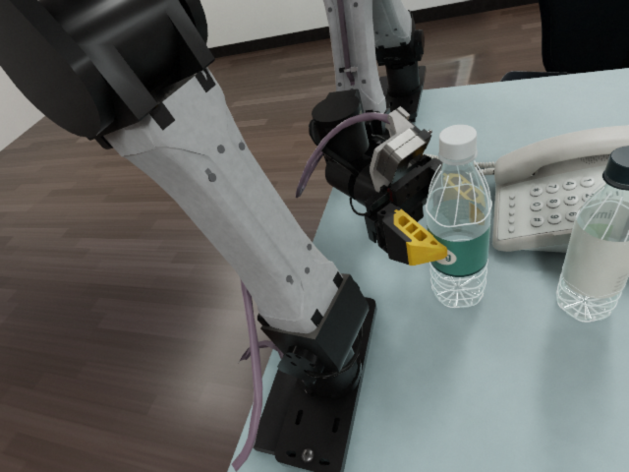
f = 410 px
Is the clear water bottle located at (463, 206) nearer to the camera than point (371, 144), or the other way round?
the clear water bottle located at (463, 206)
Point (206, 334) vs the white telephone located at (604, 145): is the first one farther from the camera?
yep
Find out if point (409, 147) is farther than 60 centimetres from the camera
nope
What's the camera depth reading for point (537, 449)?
about 36.7 centimetres
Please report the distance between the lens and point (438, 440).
about 39.3 centimetres
